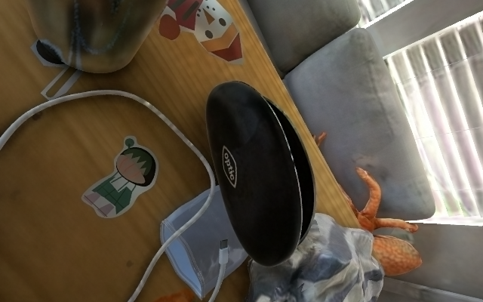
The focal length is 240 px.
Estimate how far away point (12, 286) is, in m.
0.144
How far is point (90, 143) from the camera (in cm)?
18.1
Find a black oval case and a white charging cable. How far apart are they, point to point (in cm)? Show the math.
Black oval case: pixel (255, 204), depth ≈ 17.4 cm
White charging cable: pixel (28, 115), depth ≈ 15.7 cm
Gap across the image ≈ 16.3 cm
Depth gap = 17.4 - 15.7 = 1.7 cm
Distance = sqrt(gap across the image^2 + depth gap^2) = sqrt(16.3^2 + 1.7^2) = 16.4 cm
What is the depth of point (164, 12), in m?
0.237
